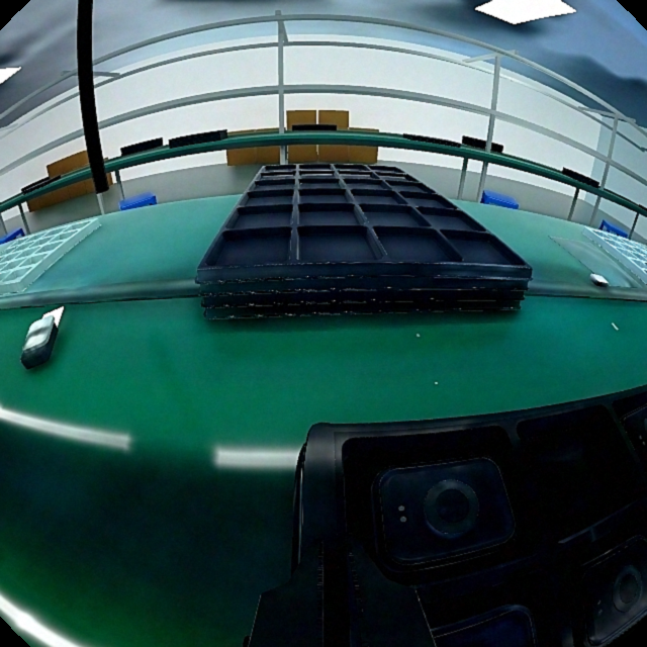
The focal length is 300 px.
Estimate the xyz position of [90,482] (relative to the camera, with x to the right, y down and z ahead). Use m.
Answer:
(-0.133, 0.091, 0.118)

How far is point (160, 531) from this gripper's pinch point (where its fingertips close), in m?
0.093

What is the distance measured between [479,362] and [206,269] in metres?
0.210

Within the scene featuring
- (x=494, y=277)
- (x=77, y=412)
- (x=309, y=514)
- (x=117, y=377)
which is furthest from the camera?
(x=494, y=277)

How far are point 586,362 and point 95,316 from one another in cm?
46.1

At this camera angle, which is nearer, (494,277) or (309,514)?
(309,514)

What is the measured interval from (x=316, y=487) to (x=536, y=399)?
0.172 metres

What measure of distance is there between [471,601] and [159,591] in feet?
0.422

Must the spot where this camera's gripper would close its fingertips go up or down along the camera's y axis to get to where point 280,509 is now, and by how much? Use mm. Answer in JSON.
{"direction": "down", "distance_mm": 20}

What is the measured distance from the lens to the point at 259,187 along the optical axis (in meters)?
0.429

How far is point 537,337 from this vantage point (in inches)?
8.67

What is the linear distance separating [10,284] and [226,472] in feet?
1.478

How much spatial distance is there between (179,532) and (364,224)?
27.5 centimetres

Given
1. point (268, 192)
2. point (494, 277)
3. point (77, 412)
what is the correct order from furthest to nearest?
point (268, 192) > point (494, 277) > point (77, 412)

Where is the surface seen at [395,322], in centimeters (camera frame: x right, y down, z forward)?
(5.7, 0.0, 23.3)

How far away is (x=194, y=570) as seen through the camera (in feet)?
0.310

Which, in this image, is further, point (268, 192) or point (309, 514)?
point (268, 192)

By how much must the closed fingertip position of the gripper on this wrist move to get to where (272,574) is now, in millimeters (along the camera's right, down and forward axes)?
(-26, 41, 16)

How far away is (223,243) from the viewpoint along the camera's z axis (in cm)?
25.8

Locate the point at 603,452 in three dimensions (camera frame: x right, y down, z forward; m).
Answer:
(0.142, 0.066, 0.096)

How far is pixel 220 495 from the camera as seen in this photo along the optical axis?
126mm

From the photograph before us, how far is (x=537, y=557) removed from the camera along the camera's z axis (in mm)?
59

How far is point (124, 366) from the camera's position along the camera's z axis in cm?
19.0

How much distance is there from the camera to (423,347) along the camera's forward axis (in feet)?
0.694

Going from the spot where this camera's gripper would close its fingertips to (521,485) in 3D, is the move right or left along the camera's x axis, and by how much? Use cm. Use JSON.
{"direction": "right", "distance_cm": 7.0}

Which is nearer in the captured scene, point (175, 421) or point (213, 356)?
point (175, 421)

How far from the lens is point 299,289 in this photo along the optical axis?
0.722 feet
